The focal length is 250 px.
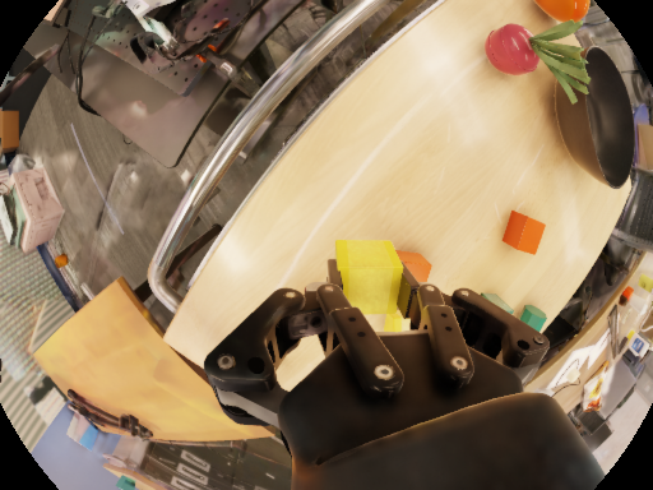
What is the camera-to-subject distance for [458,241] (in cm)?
22.6

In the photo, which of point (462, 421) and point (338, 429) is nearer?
point (462, 421)

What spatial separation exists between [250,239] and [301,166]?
7.9 cm

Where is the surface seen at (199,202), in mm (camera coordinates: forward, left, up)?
(228, 128, 43)

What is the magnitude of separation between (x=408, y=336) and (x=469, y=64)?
9.67 inches

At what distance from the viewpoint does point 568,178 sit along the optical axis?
20.3 centimetres

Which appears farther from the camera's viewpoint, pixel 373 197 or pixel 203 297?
pixel 203 297

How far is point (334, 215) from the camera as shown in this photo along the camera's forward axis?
0.701 feet

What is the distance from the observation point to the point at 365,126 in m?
0.189

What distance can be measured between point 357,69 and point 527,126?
0.196 metres

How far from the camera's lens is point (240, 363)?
0.066 m

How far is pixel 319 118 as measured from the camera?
186 mm

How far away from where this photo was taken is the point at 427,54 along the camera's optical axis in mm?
165

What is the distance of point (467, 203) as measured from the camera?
0.213 m

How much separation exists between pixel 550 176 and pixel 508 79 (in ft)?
0.403

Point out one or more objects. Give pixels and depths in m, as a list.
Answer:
- red radish (504,45): 0.124 m

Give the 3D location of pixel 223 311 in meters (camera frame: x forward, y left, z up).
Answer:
(0.244, 0.109, -0.071)

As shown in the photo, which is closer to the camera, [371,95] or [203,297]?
[371,95]
